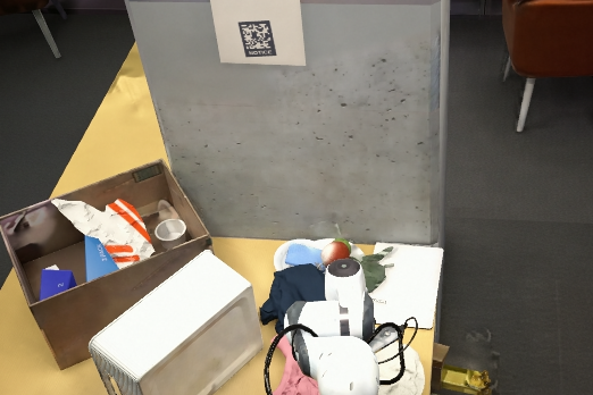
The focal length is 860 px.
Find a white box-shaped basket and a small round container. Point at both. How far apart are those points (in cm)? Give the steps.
White box-shaped basket: at (208, 346), depth: about 207.9 cm
Small round container: at (167, 232), depth: about 247.9 cm
Gap in the image plane: about 32.6 cm
Depth gap = 247.9 - 207.9 = 40.0 cm
Distance = sqrt(gap in the image plane^2 + depth gap^2) = sqrt(32.6^2 + 40.0^2) = 51.6 cm
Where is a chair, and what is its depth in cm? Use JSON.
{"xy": [532, 20], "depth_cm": 349.2}
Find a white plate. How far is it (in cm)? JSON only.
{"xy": [281, 250], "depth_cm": 247.8}
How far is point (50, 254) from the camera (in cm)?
245.3
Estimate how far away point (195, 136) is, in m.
2.328
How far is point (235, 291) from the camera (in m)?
2.065
